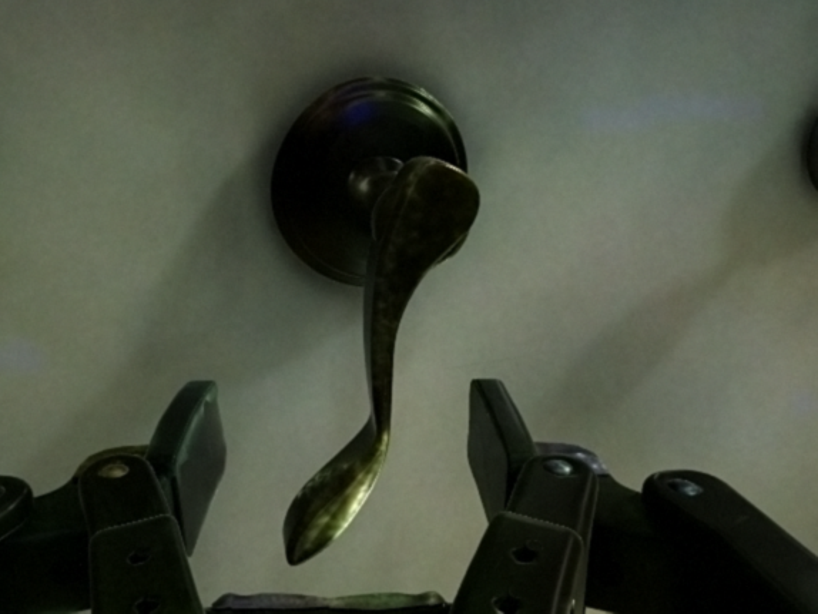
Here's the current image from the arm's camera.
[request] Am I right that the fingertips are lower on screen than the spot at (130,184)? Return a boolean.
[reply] True
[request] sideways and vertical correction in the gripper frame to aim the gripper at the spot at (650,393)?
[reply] Right: 12.6 centimeters, then down: 4.8 centimeters
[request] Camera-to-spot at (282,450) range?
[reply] 24.6 centimeters
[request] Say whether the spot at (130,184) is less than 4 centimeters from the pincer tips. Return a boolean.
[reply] False
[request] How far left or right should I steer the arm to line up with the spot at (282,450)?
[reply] Left: 2.5 centimeters
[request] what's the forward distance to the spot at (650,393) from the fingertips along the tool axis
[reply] 11.1 centimeters
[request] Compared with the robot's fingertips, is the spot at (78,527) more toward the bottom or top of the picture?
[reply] Bottom
